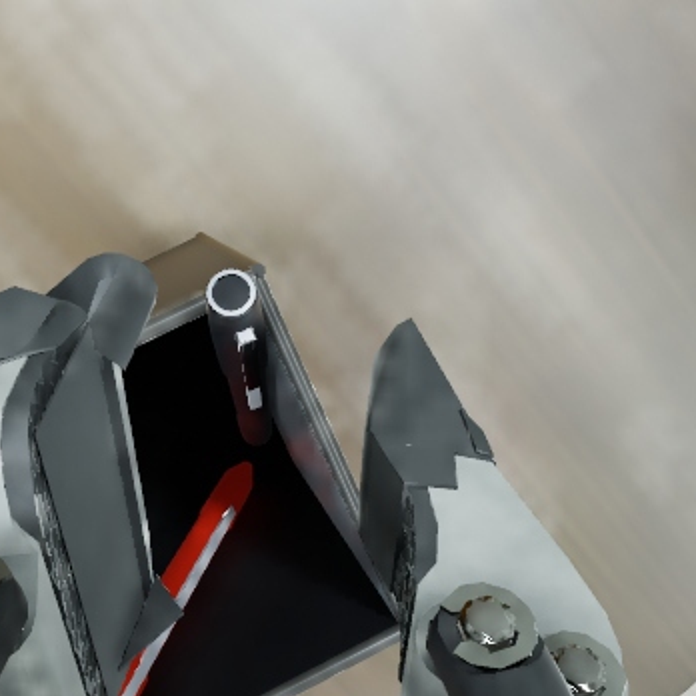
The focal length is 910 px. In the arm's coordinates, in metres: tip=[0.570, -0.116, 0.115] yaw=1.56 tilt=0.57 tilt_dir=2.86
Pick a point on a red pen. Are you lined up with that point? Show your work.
Red pen: pixel (201, 543)
Going straight down, the gripper lands at: (234, 335)
Offset right in the picture ≈ -0.001 m
Offset up in the picture ≈ -0.071 m
Picture right, in the arm's axes = (cos(yaw), sin(yaw)) = (cos(1.56), sin(1.56)) = (0.011, 1.000)
Picture up, in the arm's axes = (-sin(yaw), cos(yaw)) = (-1.000, 0.011)
Move = offset right · picture right + offset up · picture up = -0.001 · (0.011, 1.000) + (-0.071) · (-1.000, 0.011) = (0.071, -0.002) m
Target = tip + move = (0.570, -0.116) + (0.071, -0.002) = (0.641, -0.118) m
Length of the move = √(0.071² + (-0.002)²) = 0.071 m
Lined up (within 0.02 m)? 0.071 ≥ 0.02, so no
